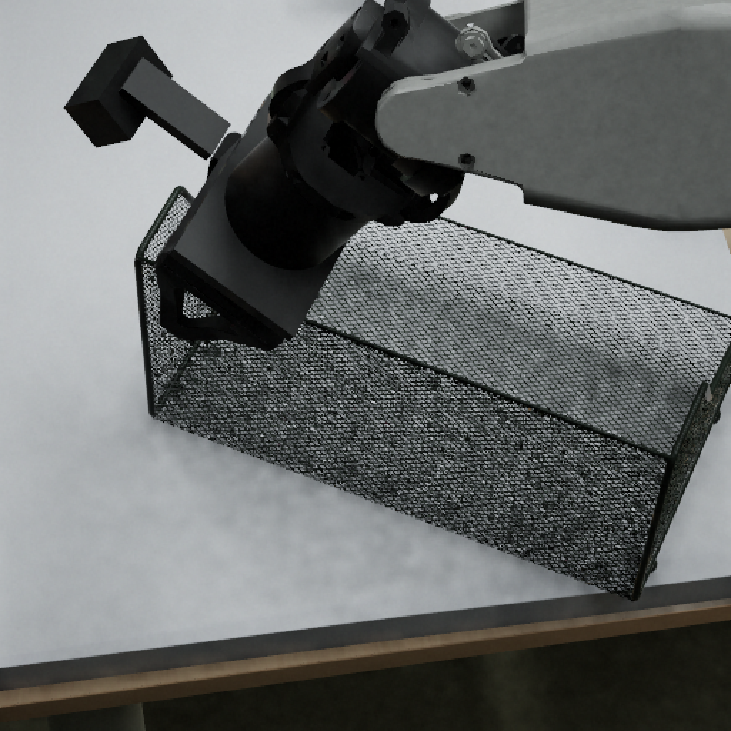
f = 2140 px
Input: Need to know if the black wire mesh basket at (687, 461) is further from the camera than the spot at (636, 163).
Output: yes
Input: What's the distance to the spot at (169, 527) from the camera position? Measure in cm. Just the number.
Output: 118.1
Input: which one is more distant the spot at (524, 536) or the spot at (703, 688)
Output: spot at (703, 688)
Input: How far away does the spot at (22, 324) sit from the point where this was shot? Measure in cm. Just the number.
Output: 125.9
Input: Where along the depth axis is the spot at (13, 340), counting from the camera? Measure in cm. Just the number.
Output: 125.3
